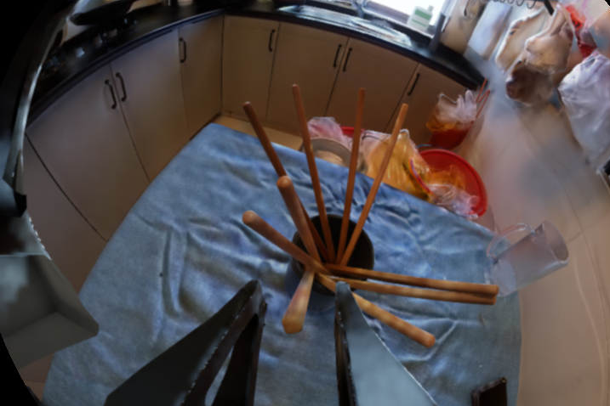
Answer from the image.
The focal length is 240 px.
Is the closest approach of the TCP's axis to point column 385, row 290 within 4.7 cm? nope
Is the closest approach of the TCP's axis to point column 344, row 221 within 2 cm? nope
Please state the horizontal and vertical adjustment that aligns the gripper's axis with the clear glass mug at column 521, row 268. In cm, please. You'd move 32.9 cm to the right and 15.0 cm down.
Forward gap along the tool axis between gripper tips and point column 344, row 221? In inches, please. About 5.1 in, forward only.
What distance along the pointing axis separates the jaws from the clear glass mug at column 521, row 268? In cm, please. 13.7 cm or so.
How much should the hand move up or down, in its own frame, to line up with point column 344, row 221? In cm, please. For the arm to point straight at point column 344, row 221, its up/down shift in the gripper's frame is 4.8 cm down.
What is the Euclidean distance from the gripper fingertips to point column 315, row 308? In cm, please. Estimated at 17.8 cm.
